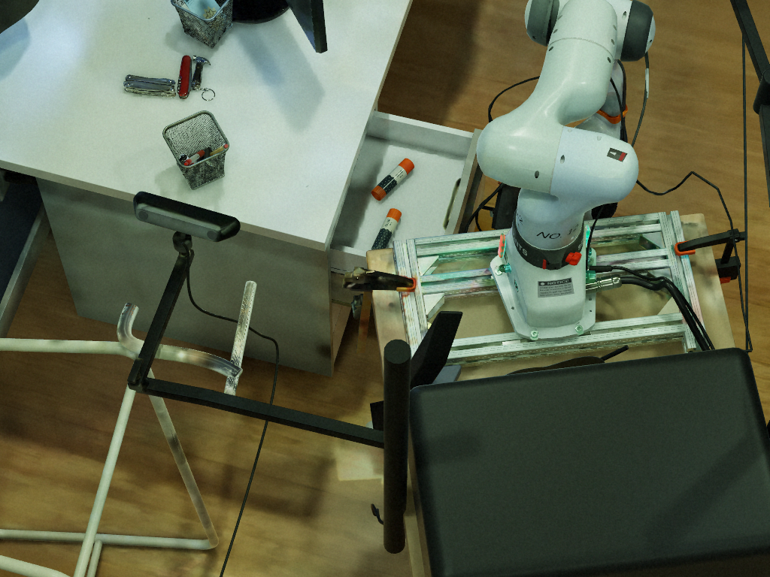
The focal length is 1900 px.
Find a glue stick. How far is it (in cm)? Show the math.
Pixel: (381, 191)
Edge pixels: (374, 197), (403, 168)
Span in pixels = √((403 - 374)² + (197 - 168)²) = 41 px
True span ≈ 8.2 cm
Depth = focal length · true span / span in pixels = 1900 · 8.2 / 41 = 380.0 cm
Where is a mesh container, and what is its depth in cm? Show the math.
Pixel: (191, 173)
Edge pixels: (185, 117), (217, 180)
Span in pixels = √((217 - 185)² + (180 - 117)²) = 71 px
True span ≈ 13.4 cm
Depth = focal length · true span / span in pixels = 1900 · 13.4 / 71 = 358.6 cm
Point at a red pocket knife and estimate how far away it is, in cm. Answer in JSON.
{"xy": [186, 90], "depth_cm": 355.5}
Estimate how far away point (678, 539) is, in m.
2.89
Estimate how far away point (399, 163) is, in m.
3.76
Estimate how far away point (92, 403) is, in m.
4.08
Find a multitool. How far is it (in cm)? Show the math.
Pixel: (165, 89)
Edge pixels: (123, 83), (176, 89)
Span in pixels = √((176 - 123)² + (89 - 83)²) = 53 px
True span ≈ 10.2 cm
Depth = focal length · true span / span in pixels = 1900 · 10.2 / 53 = 365.7 cm
